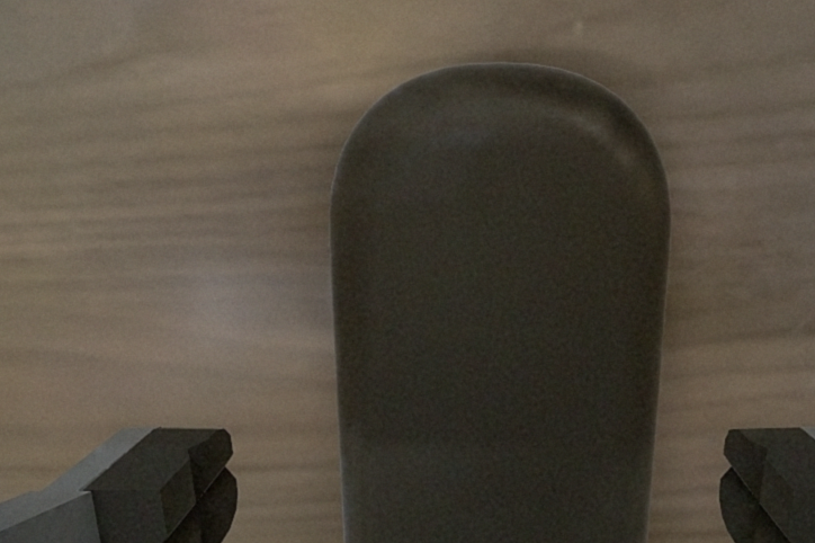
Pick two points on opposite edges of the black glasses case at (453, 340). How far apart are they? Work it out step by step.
Physical span ≈ 5.9 cm
Edges: (334, 340), (662, 340)
Apparent span = 662 - 334 = 328 px
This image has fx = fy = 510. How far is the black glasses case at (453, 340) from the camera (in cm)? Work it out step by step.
Depth = focal length * physical span / apparent span = 510 * 5.9 / 328 = 9.2 cm
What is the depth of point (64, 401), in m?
0.13
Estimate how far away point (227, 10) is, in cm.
11.2
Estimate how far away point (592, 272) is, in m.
0.09
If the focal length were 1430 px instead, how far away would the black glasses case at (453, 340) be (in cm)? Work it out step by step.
Depth = focal length * physical span / apparent span = 1430 * 5.9 / 328 = 25.7 cm
